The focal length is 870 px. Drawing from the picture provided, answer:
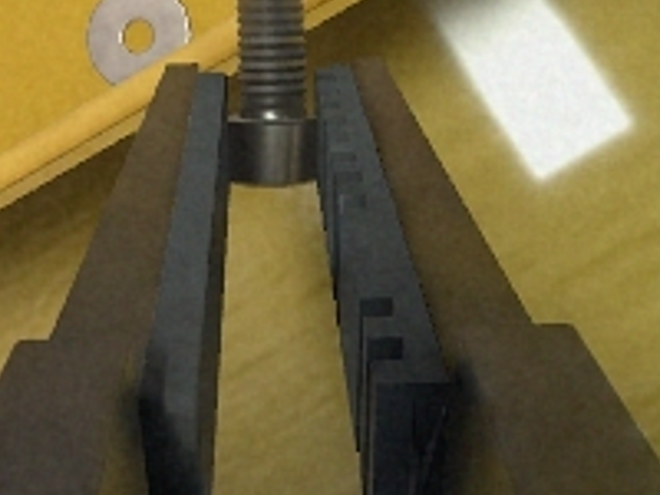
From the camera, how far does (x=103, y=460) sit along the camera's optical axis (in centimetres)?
3.6

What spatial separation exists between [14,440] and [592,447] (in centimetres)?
2.4

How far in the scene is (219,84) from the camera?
3.45 inches

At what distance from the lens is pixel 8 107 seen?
195 mm

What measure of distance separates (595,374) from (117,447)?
2.2 cm

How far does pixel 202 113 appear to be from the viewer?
0.264ft

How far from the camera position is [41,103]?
194mm

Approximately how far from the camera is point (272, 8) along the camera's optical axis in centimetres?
8.7

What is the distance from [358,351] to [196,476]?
0.013 meters

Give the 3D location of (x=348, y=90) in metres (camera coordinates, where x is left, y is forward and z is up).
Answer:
(-0.002, 0.085, 0.016)

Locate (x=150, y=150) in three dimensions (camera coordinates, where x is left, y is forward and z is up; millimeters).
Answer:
(15, 72, 8)

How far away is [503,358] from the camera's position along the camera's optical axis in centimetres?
4.2

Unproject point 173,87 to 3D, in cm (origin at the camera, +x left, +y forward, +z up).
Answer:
(1.6, 8.6, 1.6)

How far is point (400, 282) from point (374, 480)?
0.012 meters

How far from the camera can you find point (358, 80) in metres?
0.087

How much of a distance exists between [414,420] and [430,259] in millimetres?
13

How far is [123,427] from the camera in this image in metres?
0.040
